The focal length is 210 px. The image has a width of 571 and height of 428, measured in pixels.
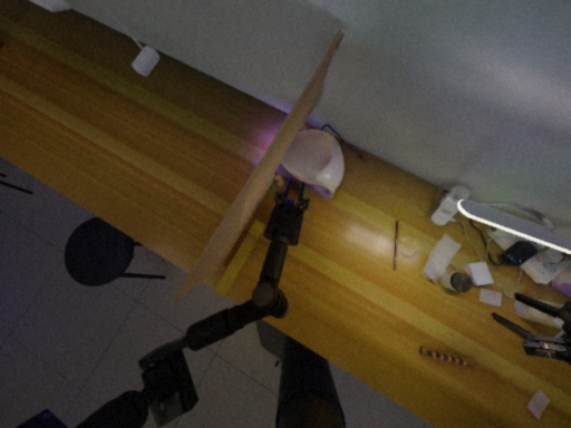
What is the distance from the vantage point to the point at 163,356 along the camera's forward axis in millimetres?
478

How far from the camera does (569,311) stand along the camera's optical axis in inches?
16.02

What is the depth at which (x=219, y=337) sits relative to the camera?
47.1cm

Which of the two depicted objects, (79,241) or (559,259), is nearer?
(559,259)

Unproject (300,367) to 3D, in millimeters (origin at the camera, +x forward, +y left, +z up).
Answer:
(634, -46, -468)

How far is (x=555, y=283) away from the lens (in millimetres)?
584

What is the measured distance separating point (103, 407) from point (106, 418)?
1.33 inches

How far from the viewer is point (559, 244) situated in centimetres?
30.4

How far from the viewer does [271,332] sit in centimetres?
126.8

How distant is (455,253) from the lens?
61.6 cm

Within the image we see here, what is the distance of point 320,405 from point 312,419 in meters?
0.05

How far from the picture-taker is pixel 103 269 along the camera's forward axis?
0.94 metres

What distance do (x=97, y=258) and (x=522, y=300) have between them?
147.4cm

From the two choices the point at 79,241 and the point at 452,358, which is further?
the point at 79,241

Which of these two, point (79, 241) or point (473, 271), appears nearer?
point (473, 271)

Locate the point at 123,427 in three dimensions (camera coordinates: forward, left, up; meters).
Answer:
(0.341, 0.266, -0.350)

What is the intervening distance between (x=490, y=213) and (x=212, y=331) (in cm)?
57.0
